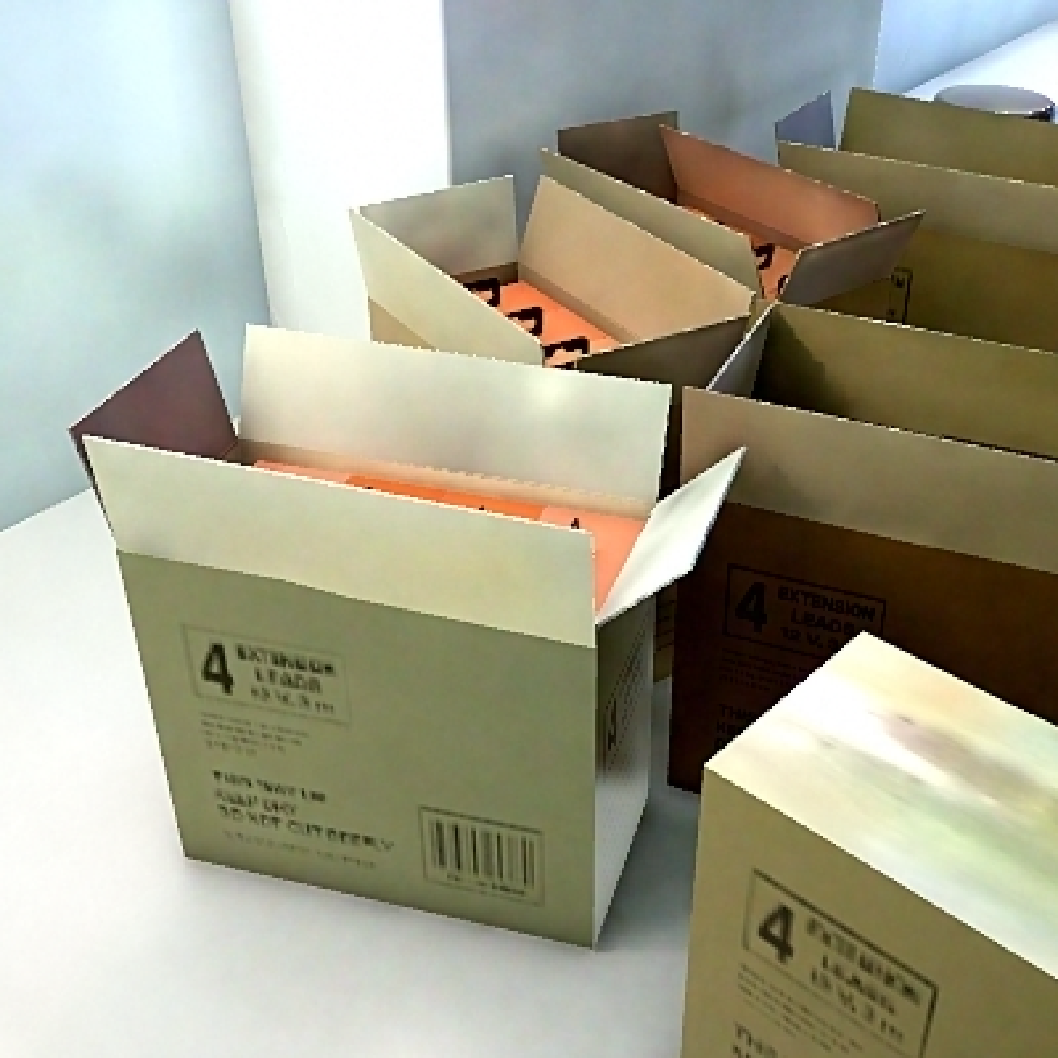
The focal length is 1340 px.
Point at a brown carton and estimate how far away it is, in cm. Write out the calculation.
Position in the image: (490, 662)
Opposite edges: (116, 551), (652, 671)
Size in the image = sqrt((652 - 116)^2 + (671 - 551)^2) = 549 px
Actual size ≈ 25.6 cm
Depth = focal length * actual size / size in the image = 1340 * 25.6 / 549 = 62.5 cm
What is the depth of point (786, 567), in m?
0.661
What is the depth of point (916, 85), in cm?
207.7
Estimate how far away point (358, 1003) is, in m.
0.639
